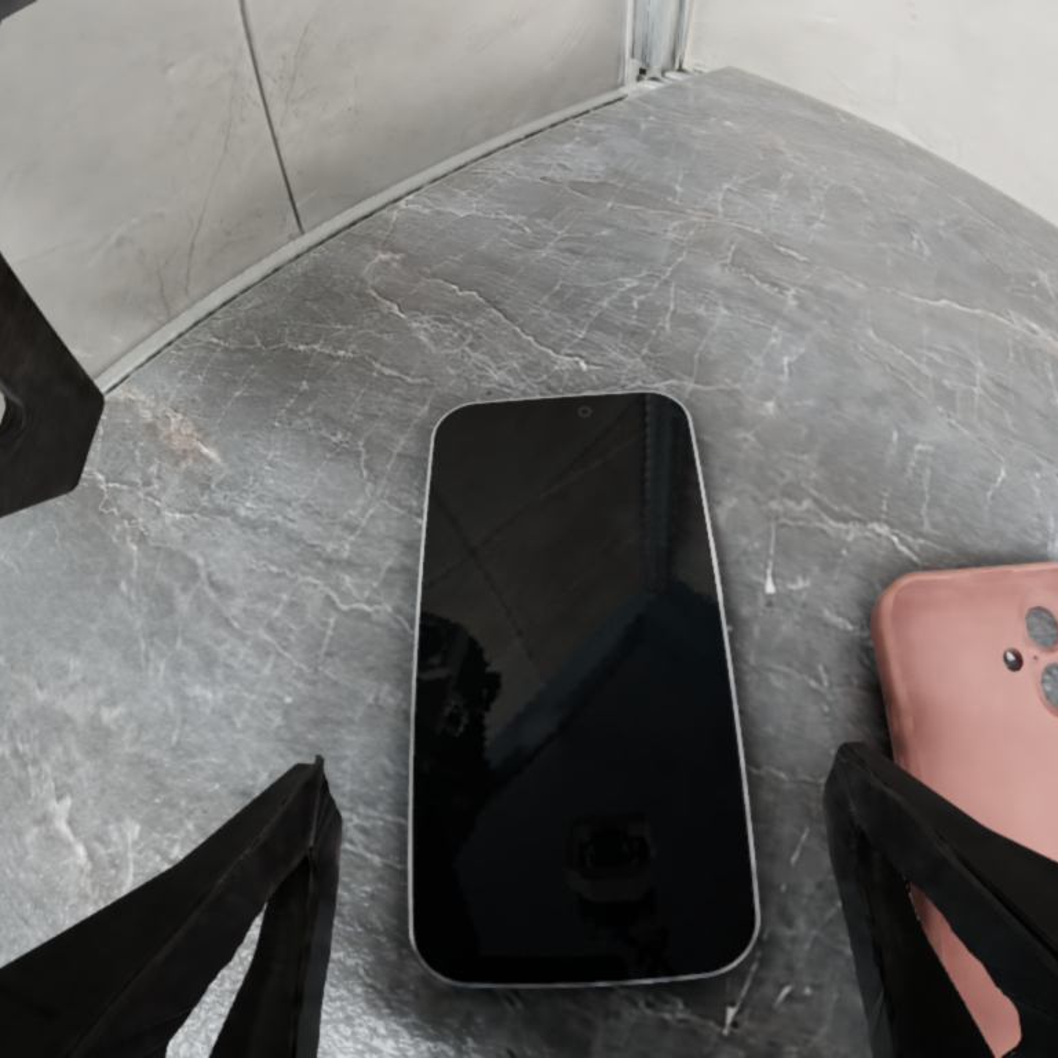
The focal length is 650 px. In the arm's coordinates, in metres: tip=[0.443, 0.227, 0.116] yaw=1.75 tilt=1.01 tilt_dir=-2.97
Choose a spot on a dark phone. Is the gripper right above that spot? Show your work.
Dark phone: pixel (619, 761)
Where the gripper would land: (580, 813)
Gap right in the image ≈ 0.009 m
Gap up in the image ≈ 0.011 m
Image right, in the arm's axes = (cos(yaw), sin(yaw)) = (cos(1.75), sin(1.75)) = (-0.178, 0.984)
Image up, in the arm's axes = (-sin(yaw), cos(yaw)) = (-0.984, -0.178)
Move = gap right × image right + gap up × image up = 0.009 × (-0.178, 0.984) + 0.011 × (-0.984, -0.178) = (-0.012, 0.007) m
New position = tip + move = (0.443, 0.227) + (-0.012, 0.007) = (0.431, 0.234) m
Length of the move = √((-0.012)² + 0.007²) = 0.014 m
Lined up (within 0.02 m)? 0.014 < 0.02, so yes
